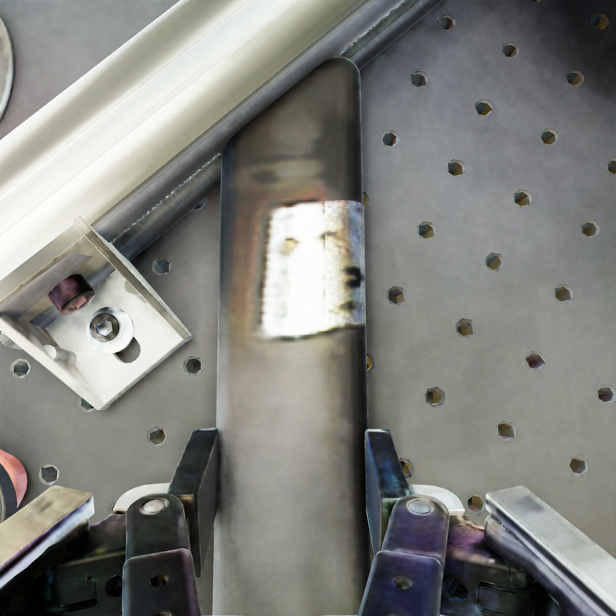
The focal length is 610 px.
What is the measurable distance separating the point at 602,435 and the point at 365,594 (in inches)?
5.23

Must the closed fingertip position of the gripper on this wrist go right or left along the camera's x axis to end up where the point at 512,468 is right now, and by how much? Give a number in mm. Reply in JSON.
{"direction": "right", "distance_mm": 70}

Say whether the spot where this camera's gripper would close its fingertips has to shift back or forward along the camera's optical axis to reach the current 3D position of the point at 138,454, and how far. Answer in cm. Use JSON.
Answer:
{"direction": "forward", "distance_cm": 1.9}

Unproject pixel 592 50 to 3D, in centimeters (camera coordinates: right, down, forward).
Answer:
(10.4, -9.4, 22.3)

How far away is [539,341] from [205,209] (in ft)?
0.40

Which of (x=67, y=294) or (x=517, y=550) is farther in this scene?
(x=67, y=294)

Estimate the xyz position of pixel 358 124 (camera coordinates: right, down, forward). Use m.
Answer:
(0.016, -0.057, 0.191)

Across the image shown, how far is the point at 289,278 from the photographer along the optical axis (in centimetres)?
17.9

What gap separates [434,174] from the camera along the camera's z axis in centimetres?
21.4

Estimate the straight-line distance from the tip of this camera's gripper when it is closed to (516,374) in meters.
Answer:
0.08

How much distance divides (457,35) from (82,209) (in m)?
0.15

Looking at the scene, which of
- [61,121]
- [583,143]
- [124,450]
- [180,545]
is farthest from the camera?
[583,143]

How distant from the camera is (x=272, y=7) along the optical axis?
7.65 inches

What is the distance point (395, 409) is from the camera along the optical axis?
0.20 meters

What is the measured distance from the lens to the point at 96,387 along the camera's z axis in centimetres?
19.6

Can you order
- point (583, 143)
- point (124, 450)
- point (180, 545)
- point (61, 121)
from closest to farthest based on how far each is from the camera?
point (180, 545), point (61, 121), point (124, 450), point (583, 143)

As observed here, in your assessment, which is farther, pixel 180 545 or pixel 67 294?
pixel 67 294

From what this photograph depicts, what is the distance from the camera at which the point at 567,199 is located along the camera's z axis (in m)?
0.21

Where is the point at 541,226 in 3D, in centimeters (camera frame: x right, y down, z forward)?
(8.1, -2.8, 21.2)

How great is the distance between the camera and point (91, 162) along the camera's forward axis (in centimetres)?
18.6

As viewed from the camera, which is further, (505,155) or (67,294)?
(505,155)

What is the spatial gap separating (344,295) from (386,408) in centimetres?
4.6

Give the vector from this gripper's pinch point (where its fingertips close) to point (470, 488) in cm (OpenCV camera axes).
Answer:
(5.7, 1.4, 1.9)

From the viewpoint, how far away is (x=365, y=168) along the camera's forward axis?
21.5 cm

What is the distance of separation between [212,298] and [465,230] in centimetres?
9.0

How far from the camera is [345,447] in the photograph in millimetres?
170

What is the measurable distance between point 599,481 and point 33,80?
247 mm
